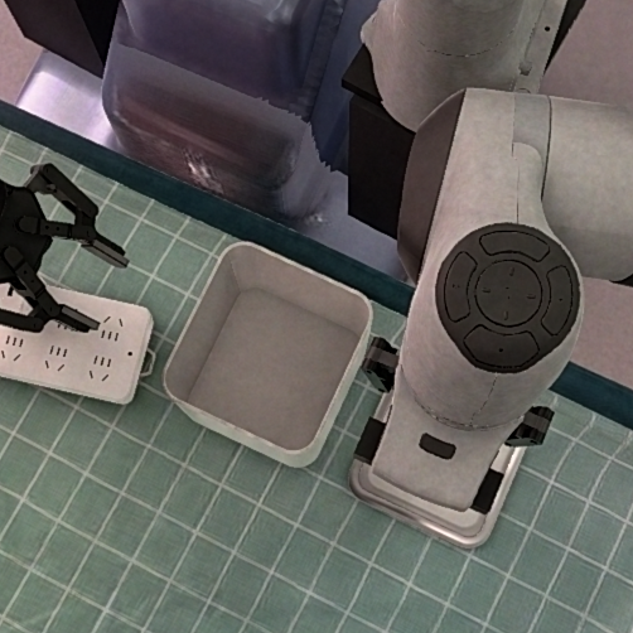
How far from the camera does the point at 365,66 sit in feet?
3.675

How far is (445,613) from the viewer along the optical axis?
39.47 inches

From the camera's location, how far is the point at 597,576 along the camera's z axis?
1.008 metres

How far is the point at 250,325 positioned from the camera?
3.510 feet

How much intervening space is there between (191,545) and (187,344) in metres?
0.194

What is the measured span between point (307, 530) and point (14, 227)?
1.230 feet

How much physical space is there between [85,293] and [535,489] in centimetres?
46.2

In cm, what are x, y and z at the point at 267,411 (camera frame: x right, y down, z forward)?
(-4.5, 8.8, 104.9)

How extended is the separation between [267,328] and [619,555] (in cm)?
38.3

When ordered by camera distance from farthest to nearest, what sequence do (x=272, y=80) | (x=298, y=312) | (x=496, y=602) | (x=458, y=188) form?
(x=272, y=80), (x=298, y=312), (x=496, y=602), (x=458, y=188)

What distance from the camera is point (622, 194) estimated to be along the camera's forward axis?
0.579 m

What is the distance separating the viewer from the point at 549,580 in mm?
1008

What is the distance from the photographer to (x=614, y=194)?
1.901ft

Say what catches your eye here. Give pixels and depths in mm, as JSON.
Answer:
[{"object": "white bin", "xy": [296, 328], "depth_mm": 1068}]

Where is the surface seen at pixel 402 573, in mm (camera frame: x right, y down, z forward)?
(78, 231, 1012)

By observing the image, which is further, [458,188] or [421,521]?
[421,521]

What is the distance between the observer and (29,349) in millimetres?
1044

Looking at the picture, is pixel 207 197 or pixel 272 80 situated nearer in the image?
pixel 207 197
